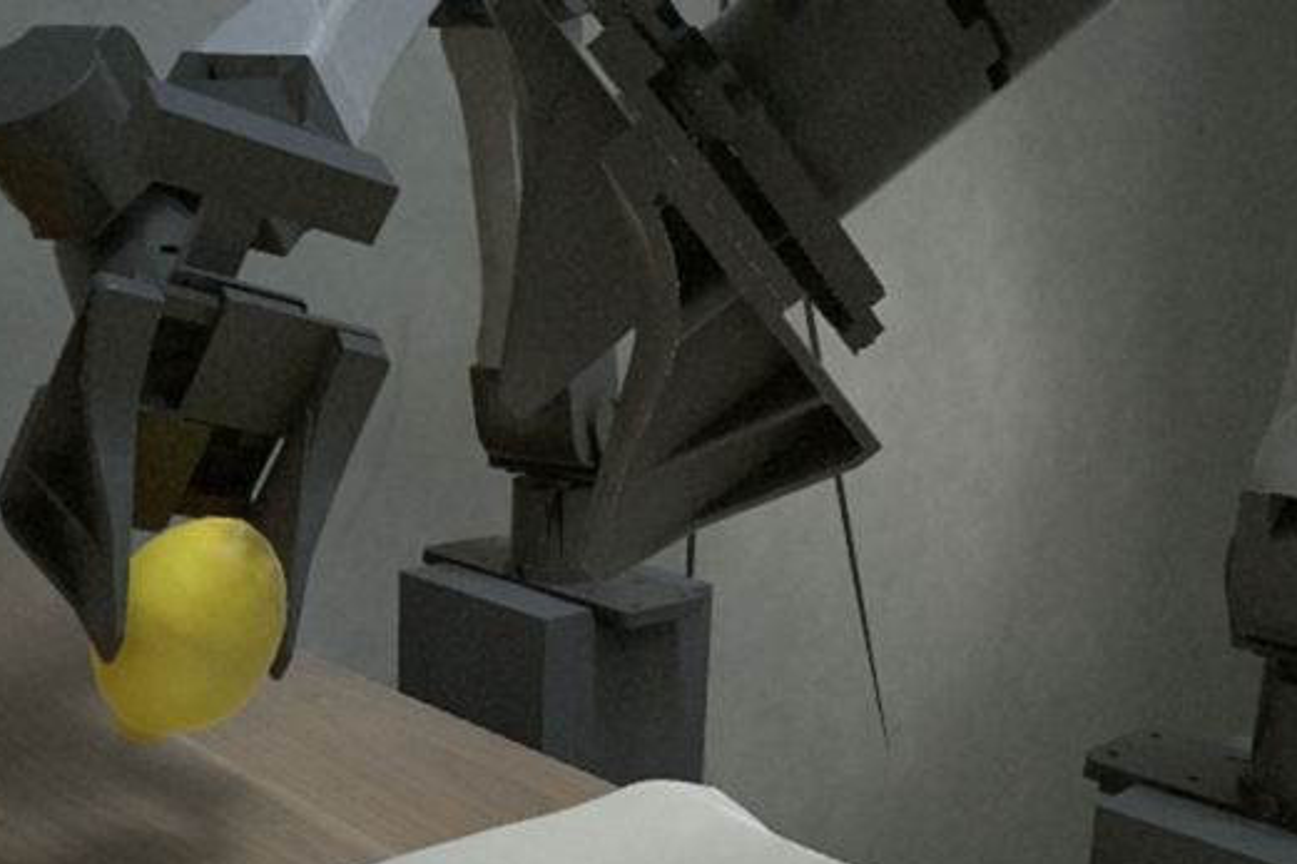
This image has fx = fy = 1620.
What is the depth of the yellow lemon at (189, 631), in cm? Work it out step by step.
Real size ≈ 5.1 cm
Opposite edges: (127, 604), (270, 666)
Apparent size = sqrt((270 - 127)^2 + (666 - 604)^2) = 156 px
Distance = focal length * real size / apparent size = 1620 * 5.1 / 156 = 53.0 cm
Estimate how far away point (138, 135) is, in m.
0.542
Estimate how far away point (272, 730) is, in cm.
72.0
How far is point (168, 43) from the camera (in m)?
1.283
